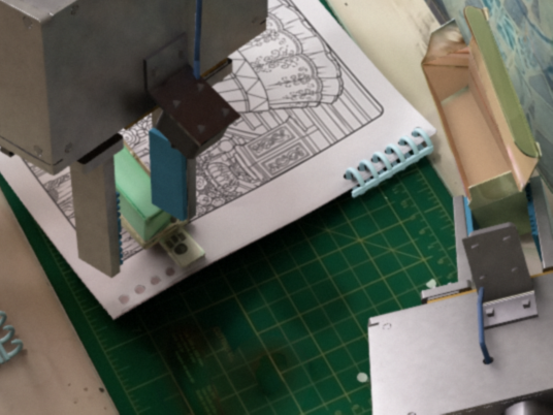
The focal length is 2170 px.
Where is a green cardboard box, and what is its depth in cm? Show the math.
Position in the image: (484, 96)
Edges: (450, 19), (523, 234)
Size in the image = √((523 − 450)² + (234 − 19)²) = 227 px
Actual size ≈ 12.2 cm
Depth = focal length × actual size ÷ size in the image = 2170 × 12.2 ÷ 227 = 116.6 cm
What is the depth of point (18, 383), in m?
1.119
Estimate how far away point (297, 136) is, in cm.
119.6
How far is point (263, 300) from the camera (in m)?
1.148
